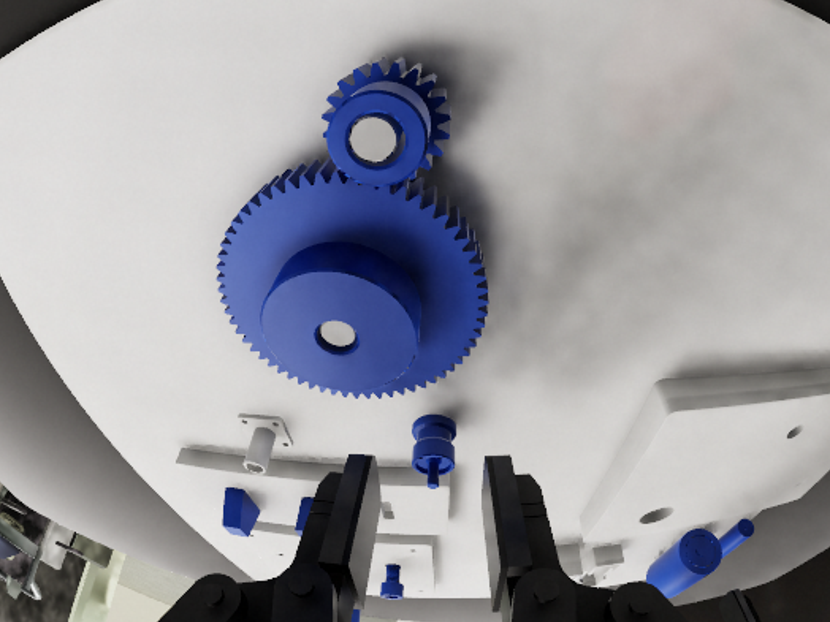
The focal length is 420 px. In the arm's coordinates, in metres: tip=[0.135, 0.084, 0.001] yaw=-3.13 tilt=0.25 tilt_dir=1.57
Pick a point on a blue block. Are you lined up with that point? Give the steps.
Blue block: at (238, 513)
Going straight down, the gripper lands at: (432, 409)
Offset right in the picture ~ -0.083 m
Offset up in the picture ~ -0.052 m
Picture right, in the arm's axes = (cos(yaw), sin(yaw)) = (cos(-3.13), sin(-3.13)) = (-1.000, -0.012)
Picture up, in the arm's axes = (-sin(yaw), cos(yaw)) = (0.012, -1.000)
Move = offset right * picture right + offset up * picture up = -0.083 * (-1.000, -0.012) + (-0.052) * (0.012, -1.000) = (0.082, 0.053) m
Goal = tip + move = (0.135, 0.084) + (0.082, 0.053) = (0.217, 0.137) m
Length of the move = sqrt(0.082**2 + 0.053**2) = 0.098 m
Lined up (within 0.02 m)? 0.098 >= 0.02, so no
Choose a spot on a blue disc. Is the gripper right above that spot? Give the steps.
Blue disc: at (422, 320)
Going straight down, the gripper lands at: (432, 409)
Offset right in the picture ~ -0.001 m
Offset up in the picture ~ 0.044 m
Picture right, in the arm's axes = (cos(yaw), sin(yaw)) = (cos(-3.13), sin(-3.13)) = (-1.000, -0.012)
Picture up, in the arm's axes = (-sin(yaw), cos(yaw)) = (0.012, -1.000)
Move = offset right * picture right + offset up * picture up = -0.001 * (-1.000, -0.012) + 0.044 * (0.012, -1.000) = (0.002, -0.044) m
Goal = tip + move = (0.135, 0.084) + (0.002, -0.044) = (0.137, 0.040) m
Length of the move = sqrt(0.002**2 + (-0.044)**2) = 0.044 m
Lined up (within 0.02 m)? 0.044 >= 0.02, so no
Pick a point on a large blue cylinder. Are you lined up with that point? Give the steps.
Large blue cylinder: at (700, 548)
Going straight down, the gripper lands at: (432, 409)
Offset right in the picture ~ 0.163 m
Offset up in the picture ~ -0.139 m
Picture right, in the arm's axes = (cos(yaw), sin(yaw)) = (cos(-3.13), sin(-3.13)) = (-1.000, -0.012)
Picture up, in the arm's axes = (-sin(yaw), cos(yaw)) = (0.012, -1.000)
Move = offset right * picture right + offset up * picture up = 0.163 * (-1.000, -0.012) + (-0.139) * (0.012, -1.000) = (-0.165, 0.137) m
Goal = tip + move = (0.135, 0.084) + (-0.165, 0.137) = (-0.030, 0.221) m
Length of the move = sqrt((-0.165)**2 + 0.137**2) = 0.214 m
Lined up (within 0.02 m)? 0.214 >= 0.02, so no
